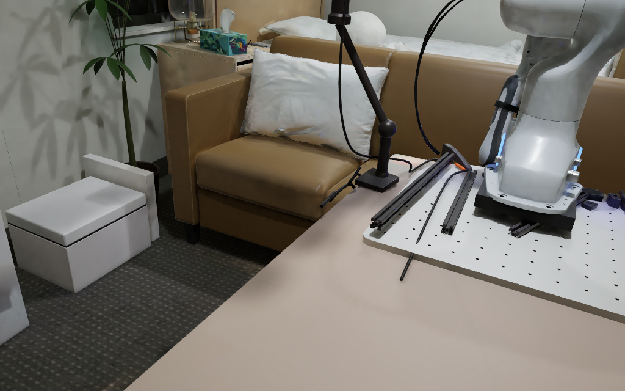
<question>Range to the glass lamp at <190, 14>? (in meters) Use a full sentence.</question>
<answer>The distance from the camera to the glass lamp at <190, 14> is 2.5 m.</answer>
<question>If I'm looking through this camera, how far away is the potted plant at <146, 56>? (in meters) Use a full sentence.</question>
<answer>The potted plant at <146, 56> lies at roughly 2.1 m from the camera.</answer>
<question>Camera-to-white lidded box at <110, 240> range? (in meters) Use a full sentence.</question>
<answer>Seen from the camera, the white lidded box at <110, 240> lies at a depth of 1.9 m.</answer>
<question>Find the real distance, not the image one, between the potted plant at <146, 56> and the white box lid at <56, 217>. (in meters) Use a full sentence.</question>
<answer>distance from the potted plant at <146, 56> to the white box lid at <56, 217> is roughly 0.8 m</answer>
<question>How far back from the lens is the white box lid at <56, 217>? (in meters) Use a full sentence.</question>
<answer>The camera is separated from the white box lid at <56, 217> by 1.8 m.</answer>
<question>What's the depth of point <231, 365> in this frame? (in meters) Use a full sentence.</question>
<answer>Seen from the camera, point <231, 365> lies at a depth of 0.6 m.</answer>
